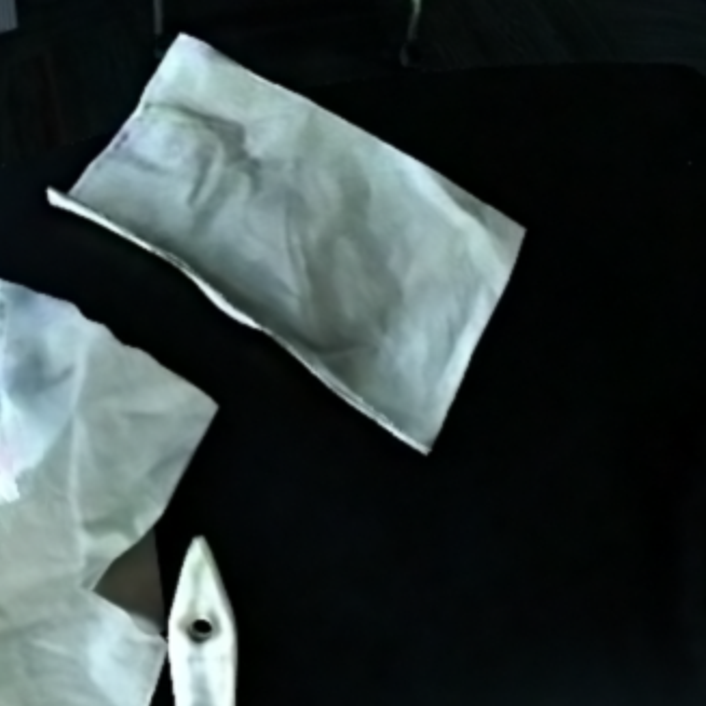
### Order point x=3, y=39 and the off-white cloth at x=350, y=216 by distance to the camera: which is closest?
Weighing point x=3, y=39 against the off-white cloth at x=350, y=216 for camera distance, the nearer is the off-white cloth at x=350, y=216.

### Range to point x=169, y=387? Use inches.
Point x=169, y=387 lies at roughly 6.6 in from the camera.

### I need to know which of point x=104, y=59 and point x=247, y=201 is farther from the camera.
Between point x=104, y=59 and point x=247, y=201, the one lying at greater depth is point x=104, y=59.

### Which is farther out, point x=499, y=111 or point x=540, y=510?
Ranking point x=499, y=111 and point x=540, y=510 by depth, the farther comes out as point x=499, y=111.

